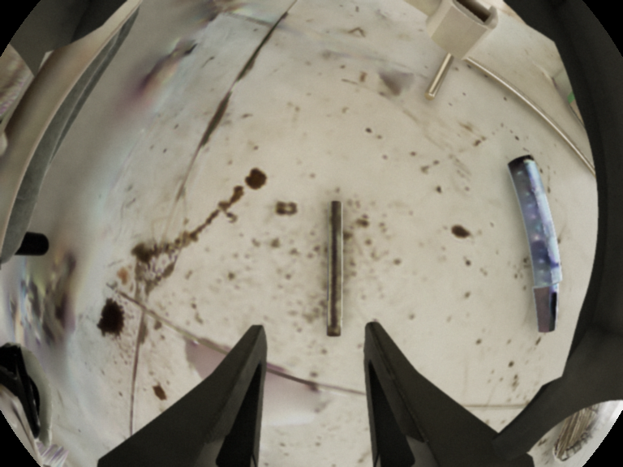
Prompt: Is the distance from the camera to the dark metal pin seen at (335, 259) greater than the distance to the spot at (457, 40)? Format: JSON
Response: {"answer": true}

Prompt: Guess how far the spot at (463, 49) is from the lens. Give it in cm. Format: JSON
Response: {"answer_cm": 7.5}

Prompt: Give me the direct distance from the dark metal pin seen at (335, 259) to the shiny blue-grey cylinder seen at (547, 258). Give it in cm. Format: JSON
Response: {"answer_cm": 16.1}

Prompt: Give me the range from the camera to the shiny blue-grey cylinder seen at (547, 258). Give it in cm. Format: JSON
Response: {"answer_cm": 12.2}

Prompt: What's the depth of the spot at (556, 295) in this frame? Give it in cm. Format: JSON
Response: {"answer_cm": 11.6}

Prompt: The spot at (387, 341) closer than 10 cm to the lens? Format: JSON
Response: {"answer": true}

